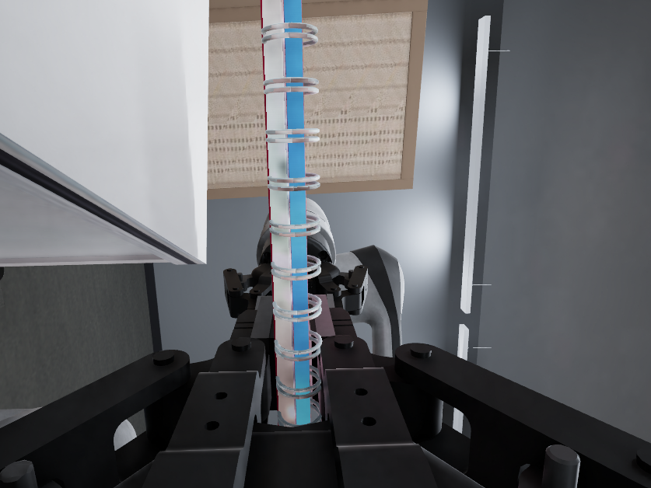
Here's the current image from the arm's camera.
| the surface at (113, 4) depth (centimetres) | 16.8 |
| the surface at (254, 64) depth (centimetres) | 118.4 |
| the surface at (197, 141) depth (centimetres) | 31.4 |
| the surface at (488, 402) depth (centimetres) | 9.1 |
